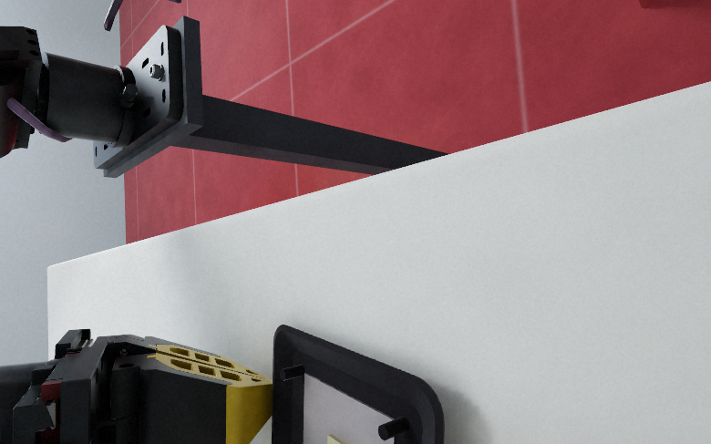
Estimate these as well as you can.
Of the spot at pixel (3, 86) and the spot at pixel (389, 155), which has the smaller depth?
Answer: the spot at pixel (3, 86)
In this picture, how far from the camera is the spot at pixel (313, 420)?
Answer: 19.2 cm
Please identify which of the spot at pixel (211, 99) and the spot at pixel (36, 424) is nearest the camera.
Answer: the spot at pixel (36, 424)
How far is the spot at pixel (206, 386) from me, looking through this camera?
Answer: 18.3 cm
